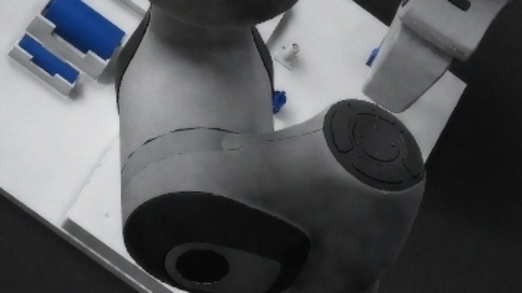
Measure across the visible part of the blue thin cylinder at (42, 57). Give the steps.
Physical size ≈ 5.0 cm
Opposite edges: (19, 41), (74, 80)
Size in pixels = √((74 - 19)² + (80 - 41)²) = 67 px
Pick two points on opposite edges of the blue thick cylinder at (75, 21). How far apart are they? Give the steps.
Physical size ≈ 6.2 cm
Opposite edges: (48, 2), (114, 49)
Size in pixels = √((114 - 48)² + (49 - 2)²) = 81 px
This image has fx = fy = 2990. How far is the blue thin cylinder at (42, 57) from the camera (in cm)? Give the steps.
Distance = focal length × physical size / size in pixels = 2990 × 5.0 / 67 = 223.1 cm
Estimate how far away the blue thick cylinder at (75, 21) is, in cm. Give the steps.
Distance = focal length × physical size / size in pixels = 2990 × 6.2 / 81 = 228.9 cm
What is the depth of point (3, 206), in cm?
218.2
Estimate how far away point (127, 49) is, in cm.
186.6
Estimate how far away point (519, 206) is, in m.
2.452
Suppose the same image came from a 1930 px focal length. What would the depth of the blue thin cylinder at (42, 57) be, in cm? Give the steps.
Distance = focal length × physical size / size in pixels = 1930 × 5.0 / 67 = 144.0 cm
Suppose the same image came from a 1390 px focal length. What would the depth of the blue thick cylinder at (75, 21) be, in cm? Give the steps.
Distance = focal length × physical size / size in pixels = 1390 × 6.2 / 81 = 106.4 cm
